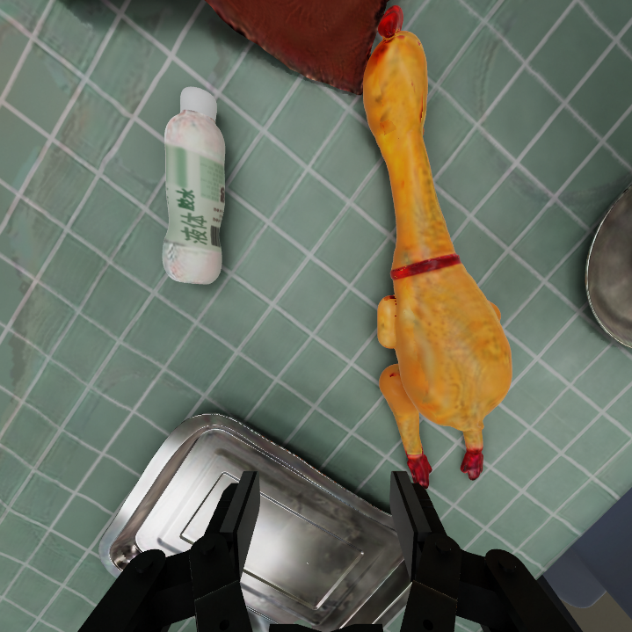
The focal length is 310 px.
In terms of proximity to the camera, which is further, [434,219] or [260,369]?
[260,369]

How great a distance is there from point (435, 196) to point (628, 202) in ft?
0.503

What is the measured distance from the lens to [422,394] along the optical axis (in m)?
0.193

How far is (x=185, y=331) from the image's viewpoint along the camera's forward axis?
246 millimetres

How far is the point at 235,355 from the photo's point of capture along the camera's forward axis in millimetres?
249

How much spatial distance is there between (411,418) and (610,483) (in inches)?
7.70

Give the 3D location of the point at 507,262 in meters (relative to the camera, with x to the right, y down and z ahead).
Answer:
(0.146, -0.041, 0.235)

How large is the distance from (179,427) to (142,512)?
3.71 inches

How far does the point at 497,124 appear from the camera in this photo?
0.717ft

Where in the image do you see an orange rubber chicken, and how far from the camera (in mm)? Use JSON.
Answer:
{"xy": [471, 378], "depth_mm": 178}

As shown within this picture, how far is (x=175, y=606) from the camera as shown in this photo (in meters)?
0.099

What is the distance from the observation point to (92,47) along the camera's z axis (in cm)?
21.7

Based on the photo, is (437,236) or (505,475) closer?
(437,236)

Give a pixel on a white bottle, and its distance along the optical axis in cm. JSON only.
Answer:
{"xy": [205, 165], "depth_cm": 19.7}

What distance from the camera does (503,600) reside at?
3.51 inches

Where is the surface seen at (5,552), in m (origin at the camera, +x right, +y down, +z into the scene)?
(-0.280, 0.214, 0.283)

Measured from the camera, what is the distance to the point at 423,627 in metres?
0.076

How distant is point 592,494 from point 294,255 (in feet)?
1.090

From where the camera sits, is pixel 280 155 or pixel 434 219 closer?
pixel 434 219
